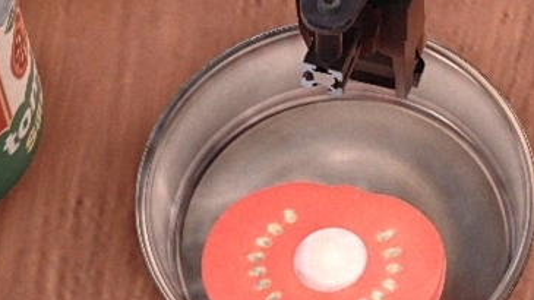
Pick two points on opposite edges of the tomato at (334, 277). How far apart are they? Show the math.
Real span ≈ 6.1 cm
Edge pixels: (203, 251), (440, 298)
Span in pixels = √((440 − 203)² + (298 − 251)²) = 242 px
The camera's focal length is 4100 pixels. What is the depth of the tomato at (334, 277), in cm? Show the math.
Distance = focal length × real span ÷ span in pixels = 4100 × 6.1 ÷ 242 = 103.3 cm
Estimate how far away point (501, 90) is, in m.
1.05
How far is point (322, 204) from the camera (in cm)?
100.9
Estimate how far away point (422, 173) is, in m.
1.04
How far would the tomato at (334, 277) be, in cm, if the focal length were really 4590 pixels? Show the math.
Distance = focal length × real span ÷ span in pixels = 4590 × 6.1 ÷ 242 = 115.7 cm
